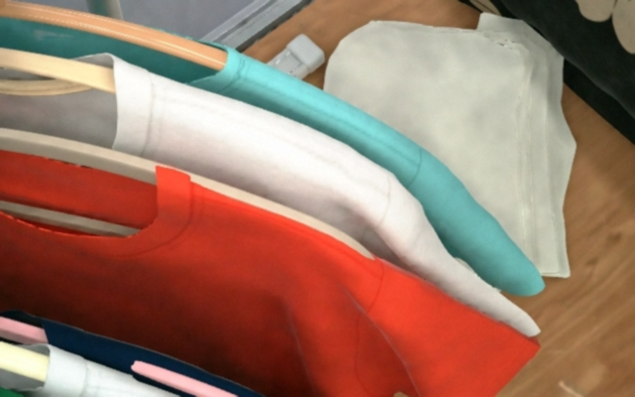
please estimate depth for the light orange hanger at pixel <73, 19>
A rough figure will do. Write numbers in words.
=> sixty-six centimetres
The light orange hanger at pixel <73, 19> to pixel <379, 138>, how far? A rough figure will do. Write numbers in words.
=> seventeen centimetres
What's the depth to the light yellow hanger at pixel <71, 69>? A rough figure will do. Write numbers in words.
=> sixty-five centimetres
Give me the depth of the pink hanger at pixel <176, 380>. A rough figure will do. Write numbers in words.
=> sixty-two centimetres
Please tell me whether pixel <383, 305> or pixel <619, 347> is farther from the camera.
=> pixel <619, 347>
Give me the depth of pixel <535, 61>. A rough figure will do. Write numbers in words.
=> one hundred twelve centimetres
